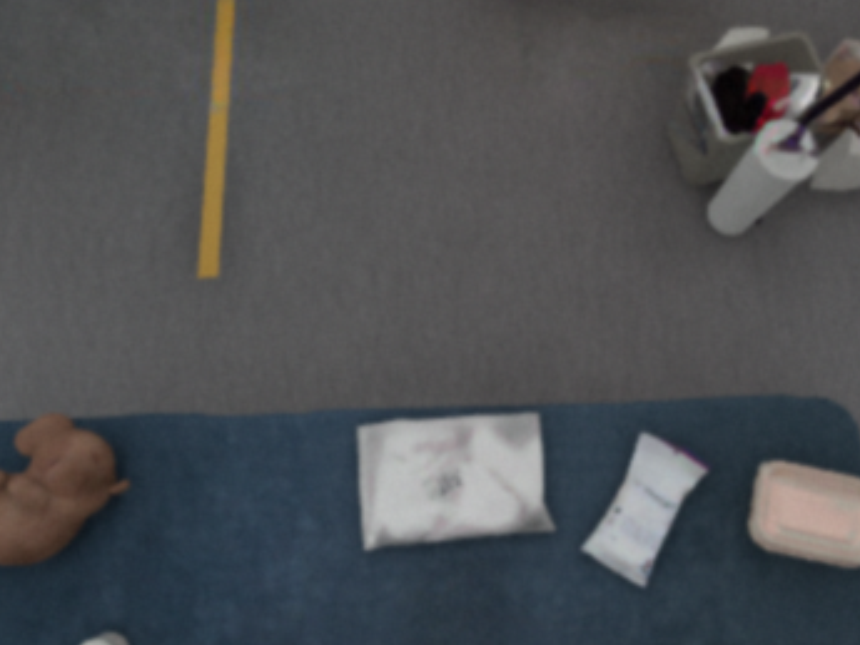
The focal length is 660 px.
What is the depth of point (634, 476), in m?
0.998
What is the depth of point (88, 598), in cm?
91.8
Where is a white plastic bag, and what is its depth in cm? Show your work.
Location: (434, 479)
Edge pixels: (359, 487), (543, 468)
Size in the image = √((543 - 359)² + (487 - 468)²) = 185 px
Physical size ≈ 27.6 cm
Distance from the camera = focal length · physical size / size in the image = 660 · 27.6 / 185 = 98.5 cm
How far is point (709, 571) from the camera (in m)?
1.008
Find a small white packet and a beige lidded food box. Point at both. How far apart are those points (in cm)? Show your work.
Small white packet: pixel (654, 506), depth ≈ 98.3 cm
Beige lidded food box: pixel (818, 499), depth ≈ 97.3 cm
Gap across the image ≈ 24.2 cm
Depth gap = 98.3 - 97.3 = 1.0 cm
Straight-line distance = √(gap across the image² + depth gap²) = √(24.2² + 1.0²) = 24.2 cm
